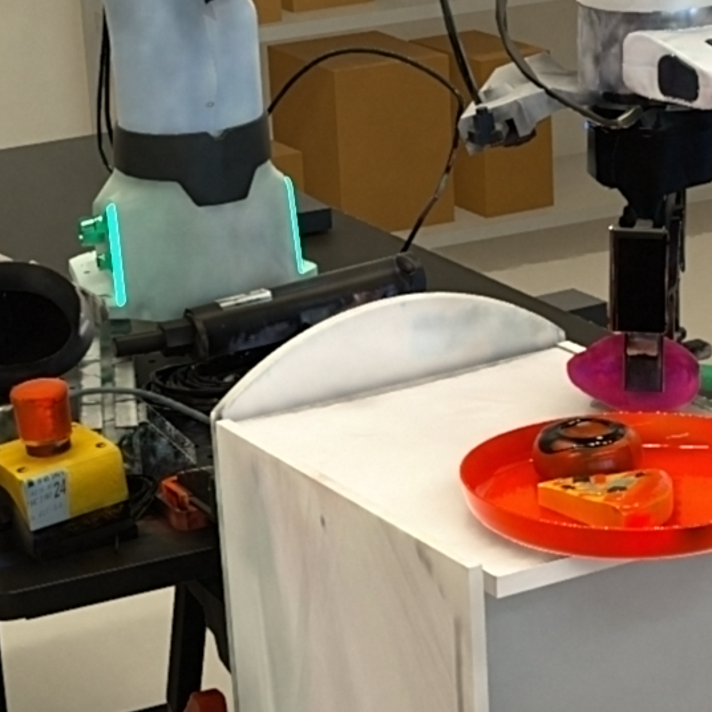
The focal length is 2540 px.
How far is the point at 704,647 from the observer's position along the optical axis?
1.381m

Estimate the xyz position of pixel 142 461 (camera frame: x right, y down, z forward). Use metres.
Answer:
(-0.145, 0.072, 1.723)

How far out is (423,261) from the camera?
225.9 cm

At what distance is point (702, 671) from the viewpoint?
138.4 cm

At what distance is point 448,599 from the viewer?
1.310 m

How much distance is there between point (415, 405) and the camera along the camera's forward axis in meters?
1.540

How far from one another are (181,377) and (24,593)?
313mm

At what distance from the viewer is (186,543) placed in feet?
5.381

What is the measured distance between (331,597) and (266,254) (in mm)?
532

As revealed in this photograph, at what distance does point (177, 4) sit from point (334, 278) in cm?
23.6

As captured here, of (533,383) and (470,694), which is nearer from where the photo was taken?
(470,694)

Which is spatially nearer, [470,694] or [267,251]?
[470,694]

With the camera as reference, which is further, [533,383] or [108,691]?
[108,691]

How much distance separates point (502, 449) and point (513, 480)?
0.024 meters

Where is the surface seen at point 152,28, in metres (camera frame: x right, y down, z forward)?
(-0.147, -0.236, 1.841)

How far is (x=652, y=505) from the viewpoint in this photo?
4.314 ft

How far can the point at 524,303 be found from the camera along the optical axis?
211.6cm
